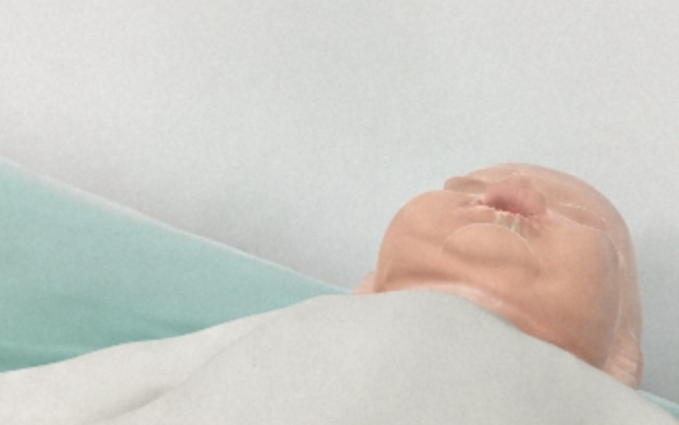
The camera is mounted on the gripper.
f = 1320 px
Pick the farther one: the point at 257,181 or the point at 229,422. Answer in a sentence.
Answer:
The point at 257,181 is deeper.
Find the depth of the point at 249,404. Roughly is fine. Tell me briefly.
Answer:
Approximately 32 centimeters.
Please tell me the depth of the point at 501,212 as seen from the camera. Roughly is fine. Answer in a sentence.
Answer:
Its depth is about 44 centimeters.
